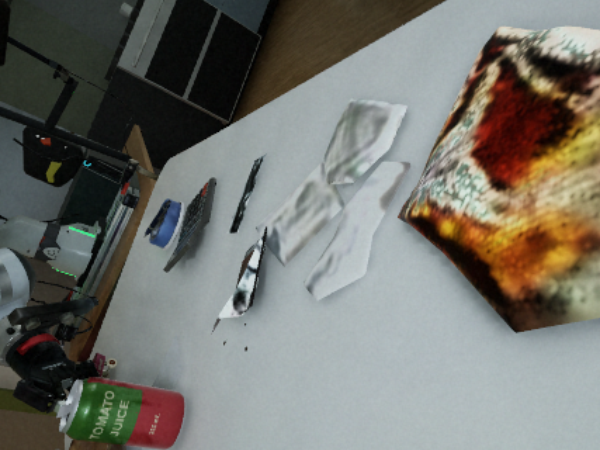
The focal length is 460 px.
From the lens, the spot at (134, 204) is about 137.4 cm away.
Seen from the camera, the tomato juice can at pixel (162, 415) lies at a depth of 51.3 cm.
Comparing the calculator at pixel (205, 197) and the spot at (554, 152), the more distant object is the calculator at pixel (205, 197).
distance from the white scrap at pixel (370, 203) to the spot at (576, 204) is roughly 17.5 cm
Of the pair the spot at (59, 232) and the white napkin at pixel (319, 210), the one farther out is the spot at (59, 232).
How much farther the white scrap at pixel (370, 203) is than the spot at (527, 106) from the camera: 12.5 cm.
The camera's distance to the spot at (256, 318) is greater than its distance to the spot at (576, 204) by 27.2 cm.
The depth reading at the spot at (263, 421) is 38.6 cm.
